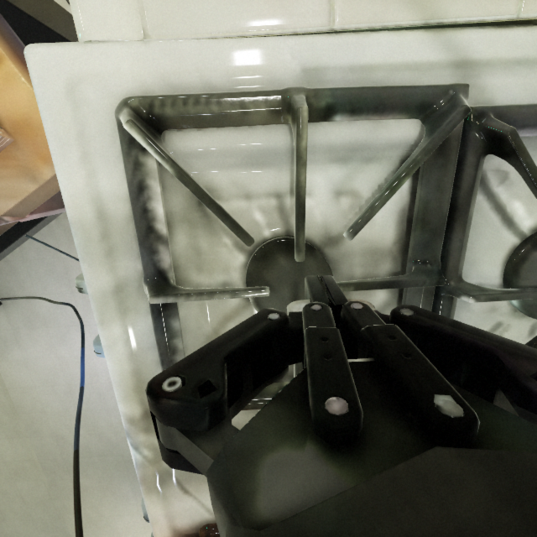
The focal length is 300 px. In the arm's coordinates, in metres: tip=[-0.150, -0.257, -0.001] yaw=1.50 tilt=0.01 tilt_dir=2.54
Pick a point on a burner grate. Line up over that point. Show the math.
Burner grate: at (440, 169)
Going straight down, the gripper lands at: (303, 255)
Error right in the picture ≈ 0.095 m
Error up in the picture ≈ 0.063 m
Picture right, in the arm's axes = (cos(yaw), sin(yaw)) = (cos(1.50), sin(1.50)) = (0.071, 0.997)
Picture up, in the arm's axes = (-sin(yaw), cos(yaw)) = (-0.997, 0.071)
Move = error right × picture right + error up × picture up = 0.095 × (0.071, 0.997) + 0.063 × (-0.997, 0.071) = (-0.056, 0.099) m
New position = tip + move = (-0.150, -0.257) + (-0.056, 0.099) = (-0.206, -0.158) m
Length of the move = √((-0.056)² + 0.099²) = 0.114 m
Lined up already (within 0.02 m)? 0.114 ≥ 0.02, so no
